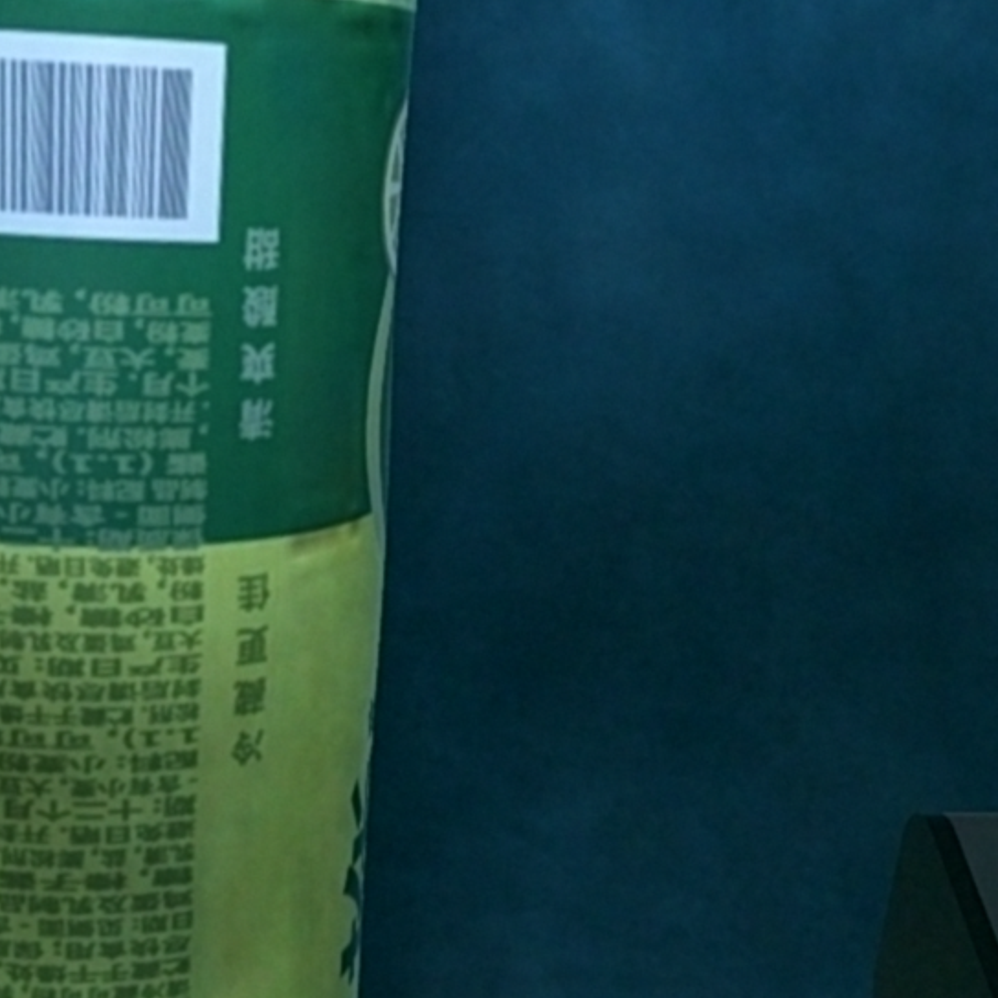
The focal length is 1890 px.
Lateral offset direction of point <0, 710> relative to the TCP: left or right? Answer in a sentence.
Compared with the jaws, point <0, 710> is off to the left.
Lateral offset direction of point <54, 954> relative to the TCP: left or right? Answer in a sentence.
Compared with the jaws, point <54, 954> is off to the left.
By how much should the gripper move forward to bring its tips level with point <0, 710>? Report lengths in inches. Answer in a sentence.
The forward offset of point <0, 710> from the gripper's fingertips along the approach axis is 1.2 in.
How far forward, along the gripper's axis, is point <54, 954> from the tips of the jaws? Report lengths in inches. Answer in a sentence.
Along where the gripper points, the separation between its tips and point <54, 954> is 0.8 in.
